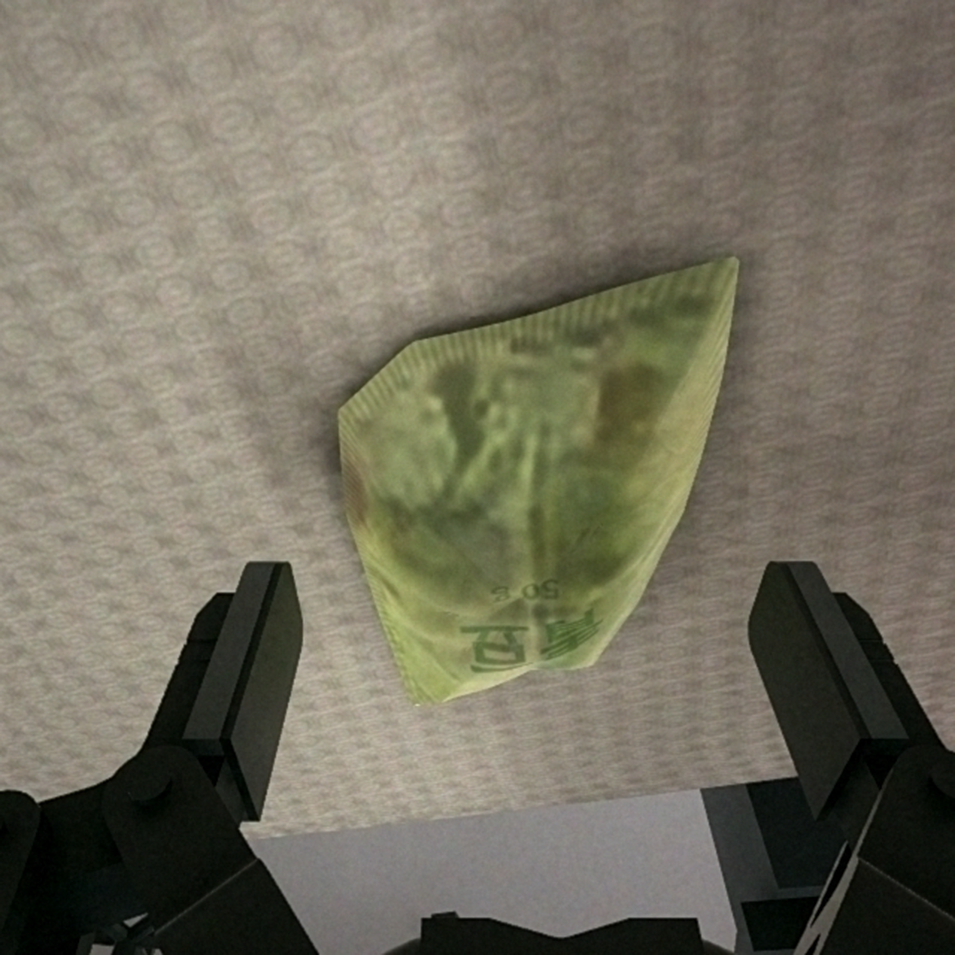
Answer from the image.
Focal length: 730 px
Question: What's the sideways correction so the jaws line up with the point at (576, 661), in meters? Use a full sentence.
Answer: For the fingers to line up with the point at (576, 661), the hand should shift 0.014 m right.

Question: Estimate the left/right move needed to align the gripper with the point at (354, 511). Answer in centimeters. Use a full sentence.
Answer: Seen from the wrist camera, the point at (354, 511) is offset from the fingertips by 3.6 cm left.

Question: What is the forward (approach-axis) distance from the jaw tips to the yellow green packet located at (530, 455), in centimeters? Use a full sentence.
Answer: Measured along the approach axis, the fingertips are short of the yellow green packet located at (530, 455) by 0.9 cm.

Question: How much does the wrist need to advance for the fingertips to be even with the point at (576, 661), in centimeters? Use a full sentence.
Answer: In the pointing direction, the distance still to close between the jaws and the point at (576, 661) is 0.8 cm.

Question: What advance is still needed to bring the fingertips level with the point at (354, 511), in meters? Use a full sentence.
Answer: The gripper's remaining advance to be level with the point at (354, 511) is 0.023 m.

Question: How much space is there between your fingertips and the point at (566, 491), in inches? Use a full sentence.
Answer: Distance from the claw tips to the point at (566, 491) is estimated at 0.7 in.

